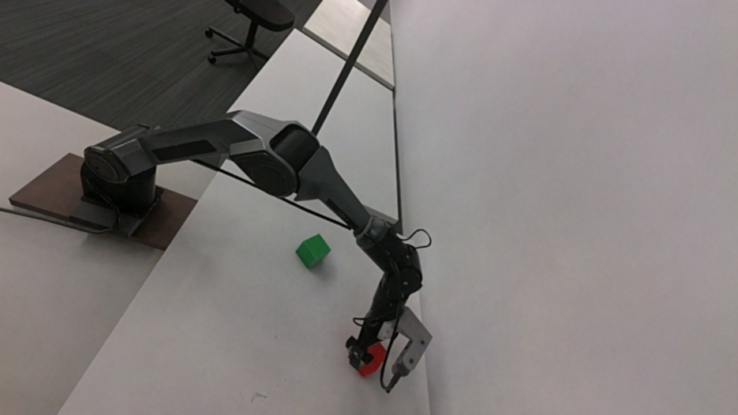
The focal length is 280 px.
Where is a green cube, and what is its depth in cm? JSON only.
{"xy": [311, 246], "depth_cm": 63.5}
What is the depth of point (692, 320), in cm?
33.6
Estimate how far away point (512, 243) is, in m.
0.596
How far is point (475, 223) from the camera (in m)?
0.717
